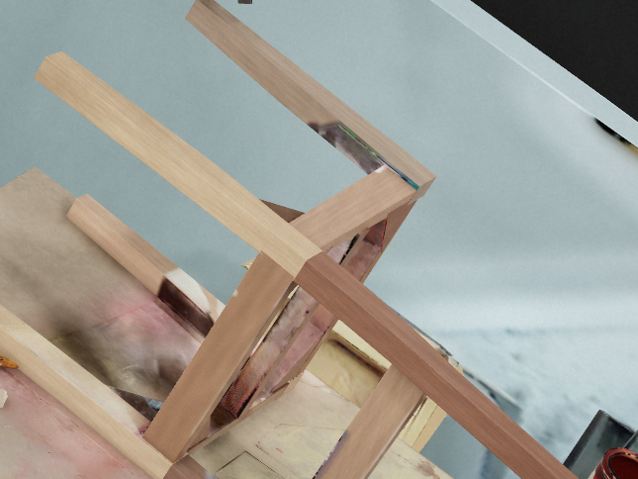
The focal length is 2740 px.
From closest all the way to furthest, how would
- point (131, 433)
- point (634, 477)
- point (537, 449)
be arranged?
point (537, 449) < point (131, 433) < point (634, 477)

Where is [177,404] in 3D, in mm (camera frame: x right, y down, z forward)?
(-199, 232, 3862)

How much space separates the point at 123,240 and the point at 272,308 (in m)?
0.612

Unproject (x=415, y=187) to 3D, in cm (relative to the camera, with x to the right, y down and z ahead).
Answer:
(14.3, -7.7, 404.4)

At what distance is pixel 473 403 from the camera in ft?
11.938

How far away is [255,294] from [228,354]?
0.103m

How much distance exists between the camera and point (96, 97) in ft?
12.362

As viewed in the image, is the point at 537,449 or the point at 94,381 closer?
the point at 537,449

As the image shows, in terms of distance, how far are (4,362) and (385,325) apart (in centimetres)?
59.5

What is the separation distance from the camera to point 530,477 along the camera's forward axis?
3.619m

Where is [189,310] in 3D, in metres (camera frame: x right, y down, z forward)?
(-0.202, 0.110, 4.277)

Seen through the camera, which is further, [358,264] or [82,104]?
[358,264]

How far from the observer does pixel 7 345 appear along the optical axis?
12.928 feet

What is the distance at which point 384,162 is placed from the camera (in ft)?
13.311

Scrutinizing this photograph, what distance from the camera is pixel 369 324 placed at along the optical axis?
369.0 cm

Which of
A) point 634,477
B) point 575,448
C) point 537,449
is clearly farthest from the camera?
point 575,448

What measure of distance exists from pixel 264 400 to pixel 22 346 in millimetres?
417

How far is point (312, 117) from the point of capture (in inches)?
161.34

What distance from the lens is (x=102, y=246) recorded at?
4327mm

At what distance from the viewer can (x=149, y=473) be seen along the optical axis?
153.74 inches

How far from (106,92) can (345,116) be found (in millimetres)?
453

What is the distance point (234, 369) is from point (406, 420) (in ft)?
0.842

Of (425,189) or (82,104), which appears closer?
(82,104)
